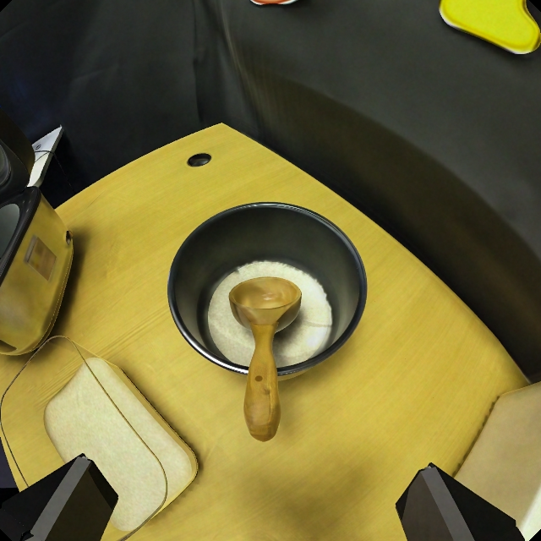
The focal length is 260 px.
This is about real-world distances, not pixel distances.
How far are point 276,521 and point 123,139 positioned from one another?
125.5cm

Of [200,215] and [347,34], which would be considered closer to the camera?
[347,34]

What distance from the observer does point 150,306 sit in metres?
0.349

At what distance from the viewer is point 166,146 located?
59.5 cm

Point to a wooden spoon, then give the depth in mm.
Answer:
[258,313], 256 mm

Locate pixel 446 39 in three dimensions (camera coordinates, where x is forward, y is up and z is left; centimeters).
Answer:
(15.5, 26.0, -19.8)

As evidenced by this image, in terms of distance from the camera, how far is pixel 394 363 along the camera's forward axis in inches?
11.87

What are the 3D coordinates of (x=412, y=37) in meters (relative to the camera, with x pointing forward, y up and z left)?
(0.188, 0.286, -0.175)

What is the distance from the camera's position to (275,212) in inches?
12.40

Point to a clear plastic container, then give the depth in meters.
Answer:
(49,374), 0.212 meters

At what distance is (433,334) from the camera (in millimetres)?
320

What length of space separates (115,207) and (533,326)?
0.775 m

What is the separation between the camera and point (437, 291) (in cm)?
35.8

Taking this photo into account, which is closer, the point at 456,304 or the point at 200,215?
the point at 456,304

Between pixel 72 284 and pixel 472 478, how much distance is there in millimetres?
665

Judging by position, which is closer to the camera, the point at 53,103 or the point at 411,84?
the point at 411,84

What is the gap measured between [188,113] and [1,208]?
67.9 centimetres

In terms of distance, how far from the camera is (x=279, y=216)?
320 mm

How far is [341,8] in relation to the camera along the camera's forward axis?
0.234 meters
